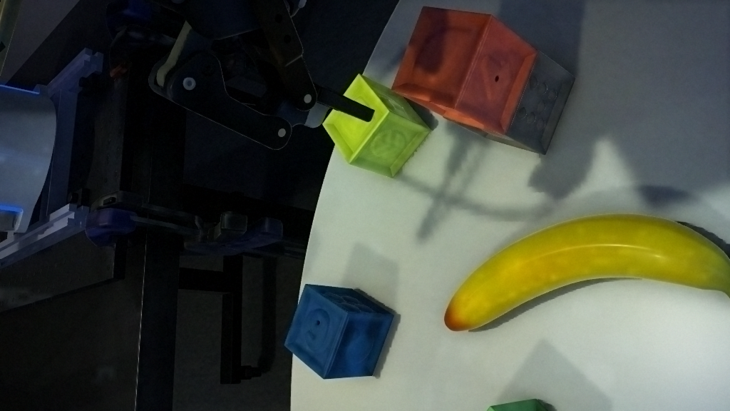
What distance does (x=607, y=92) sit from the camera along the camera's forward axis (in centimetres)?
36.4

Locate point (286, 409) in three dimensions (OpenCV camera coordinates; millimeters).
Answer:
(-227, 586, 1640)

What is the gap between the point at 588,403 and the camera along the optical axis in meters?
0.339

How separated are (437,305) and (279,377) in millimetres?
1366

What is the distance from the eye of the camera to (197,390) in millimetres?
1979

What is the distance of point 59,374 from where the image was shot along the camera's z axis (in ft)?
2.167

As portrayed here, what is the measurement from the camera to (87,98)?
0.718 metres

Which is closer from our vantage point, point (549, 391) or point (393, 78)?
point (549, 391)

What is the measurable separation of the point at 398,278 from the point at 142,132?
13.42 inches

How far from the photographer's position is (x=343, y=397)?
0.479m

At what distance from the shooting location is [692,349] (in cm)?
30.6

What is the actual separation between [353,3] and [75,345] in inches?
54.26

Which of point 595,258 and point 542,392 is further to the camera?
point 542,392

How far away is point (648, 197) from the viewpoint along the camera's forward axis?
1.102 ft

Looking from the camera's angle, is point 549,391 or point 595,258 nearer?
point 595,258

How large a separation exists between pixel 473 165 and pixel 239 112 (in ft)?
0.765

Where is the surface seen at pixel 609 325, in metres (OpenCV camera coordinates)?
(0.146, 0.071, 0.339)
